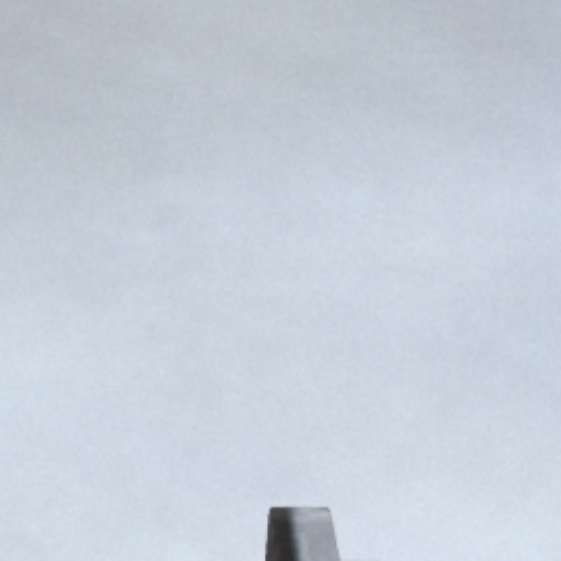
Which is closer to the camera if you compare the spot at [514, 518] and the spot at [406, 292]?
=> The spot at [406, 292]
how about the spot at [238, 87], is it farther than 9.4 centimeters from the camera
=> Yes
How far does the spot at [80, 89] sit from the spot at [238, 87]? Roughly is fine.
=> 3 centimeters
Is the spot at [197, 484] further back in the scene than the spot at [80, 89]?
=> Yes
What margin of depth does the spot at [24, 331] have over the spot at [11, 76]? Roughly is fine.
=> 4 centimeters
